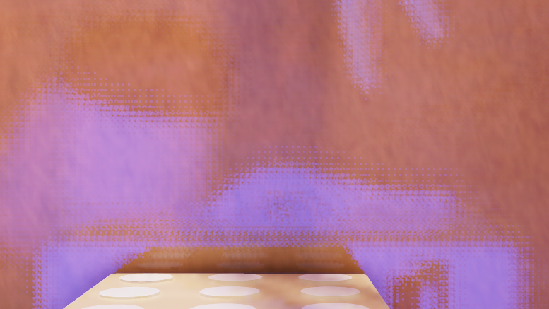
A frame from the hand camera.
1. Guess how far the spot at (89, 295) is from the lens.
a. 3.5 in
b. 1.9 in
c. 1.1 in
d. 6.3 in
d. 6.3 in
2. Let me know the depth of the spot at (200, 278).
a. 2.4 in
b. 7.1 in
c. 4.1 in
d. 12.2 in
b. 7.1 in
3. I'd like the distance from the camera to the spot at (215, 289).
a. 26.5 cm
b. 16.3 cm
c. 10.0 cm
b. 16.3 cm
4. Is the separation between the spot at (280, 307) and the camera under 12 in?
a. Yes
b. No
a. Yes
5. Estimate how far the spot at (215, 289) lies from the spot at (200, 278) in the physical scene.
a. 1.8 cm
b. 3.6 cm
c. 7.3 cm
a. 1.8 cm
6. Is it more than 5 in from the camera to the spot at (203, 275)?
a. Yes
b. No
a. Yes
